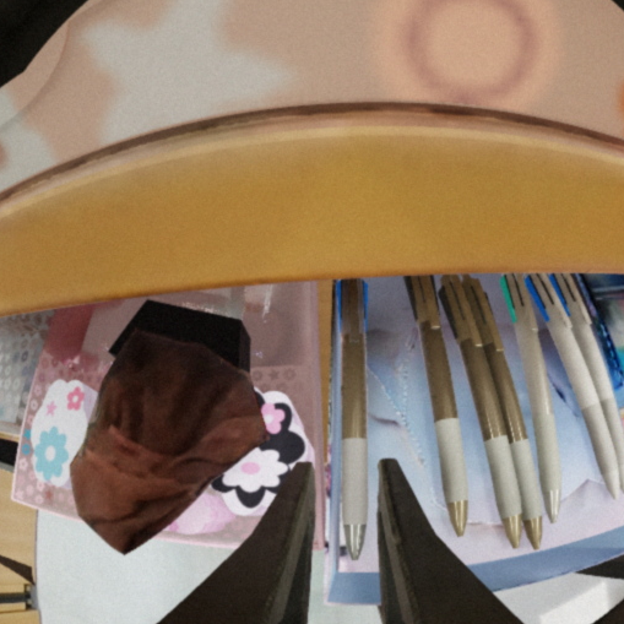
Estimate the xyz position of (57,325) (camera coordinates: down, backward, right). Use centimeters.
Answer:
(0.9, -25.8, -23.7)

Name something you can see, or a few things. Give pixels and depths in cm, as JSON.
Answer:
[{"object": "brown cloth", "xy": [173, 451], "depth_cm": 15.5}, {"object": "white pen", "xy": [590, 399], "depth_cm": 12.3}]

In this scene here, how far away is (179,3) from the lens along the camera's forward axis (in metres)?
0.021

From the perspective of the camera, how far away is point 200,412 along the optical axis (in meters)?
0.169

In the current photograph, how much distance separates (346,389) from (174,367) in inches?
4.00

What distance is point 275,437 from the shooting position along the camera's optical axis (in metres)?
0.184

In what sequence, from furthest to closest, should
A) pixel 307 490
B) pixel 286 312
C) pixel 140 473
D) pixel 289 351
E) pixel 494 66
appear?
pixel 286 312, pixel 289 351, pixel 140 473, pixel 307 490, pixel 494 66

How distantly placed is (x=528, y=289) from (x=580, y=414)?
0.247ft

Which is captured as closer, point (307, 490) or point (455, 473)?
point (307, 490)

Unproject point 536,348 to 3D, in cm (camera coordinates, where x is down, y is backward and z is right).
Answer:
(1.7, -14.0, 10.8)

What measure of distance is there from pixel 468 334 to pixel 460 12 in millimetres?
146

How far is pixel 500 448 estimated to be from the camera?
0.119 metres

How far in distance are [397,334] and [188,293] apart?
0.220 m

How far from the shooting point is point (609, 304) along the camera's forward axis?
0.180m

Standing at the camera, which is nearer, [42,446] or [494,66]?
[494,66]

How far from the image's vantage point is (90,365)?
28.0 centimetres

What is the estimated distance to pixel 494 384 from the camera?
0.137 m

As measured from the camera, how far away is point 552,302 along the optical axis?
15.3cm
